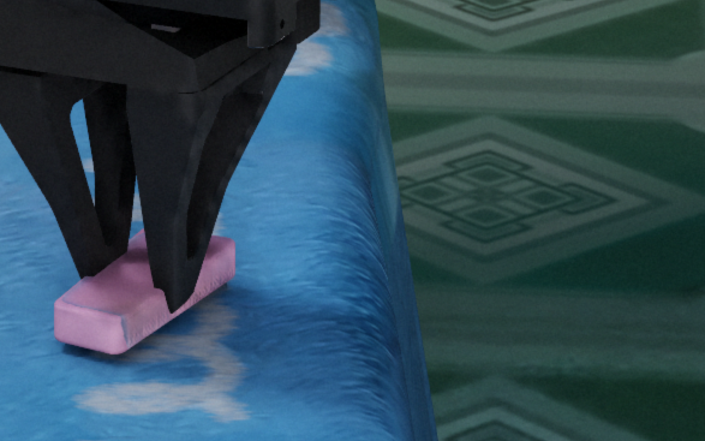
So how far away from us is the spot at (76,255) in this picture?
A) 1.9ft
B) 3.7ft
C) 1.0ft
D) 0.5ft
B) 3.7ft
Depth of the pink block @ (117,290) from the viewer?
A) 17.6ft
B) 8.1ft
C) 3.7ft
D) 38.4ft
C) 3.7ft
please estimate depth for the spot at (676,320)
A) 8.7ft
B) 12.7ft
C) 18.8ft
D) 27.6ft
A) 8.7ft
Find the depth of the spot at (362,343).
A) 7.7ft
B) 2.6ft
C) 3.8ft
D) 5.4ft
C) 3.8ft
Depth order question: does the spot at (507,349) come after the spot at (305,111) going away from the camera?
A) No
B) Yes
B) Yes
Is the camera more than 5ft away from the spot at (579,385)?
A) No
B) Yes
B) Yes
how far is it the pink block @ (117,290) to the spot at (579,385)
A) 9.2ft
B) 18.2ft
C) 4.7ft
C) 4.7ft
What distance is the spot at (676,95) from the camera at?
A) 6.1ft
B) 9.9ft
B) 9.9ft
